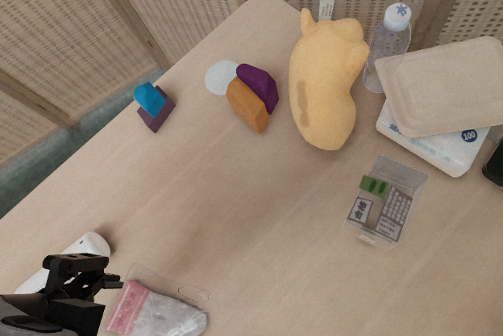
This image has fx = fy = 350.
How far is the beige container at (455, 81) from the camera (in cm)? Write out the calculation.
Real size ~ 13.1 cm
Opposite edges: (444, 44), (462, 130)
Size in pixels = sqrt((462 - 444)**2 + (130 - 44)**2) = 88 px
Distance from the camera = focal length * real size / size in pixels = 350 * 13.1 / 88 = 52.1 cm
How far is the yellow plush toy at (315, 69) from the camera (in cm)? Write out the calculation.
Real size ~ 10.6 cm
Opposite edges: (289, 64), (356, 78)
Size in pixels = sqrt((356 - 289)**2 + (78 - 64)**2) = 68 px
Distance from the camera = focal length * real size / size in pixels = 350 * 10.6 / 68 = 54.6 cm
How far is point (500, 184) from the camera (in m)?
0.498
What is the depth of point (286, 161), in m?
0.563
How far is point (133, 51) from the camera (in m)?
1.382
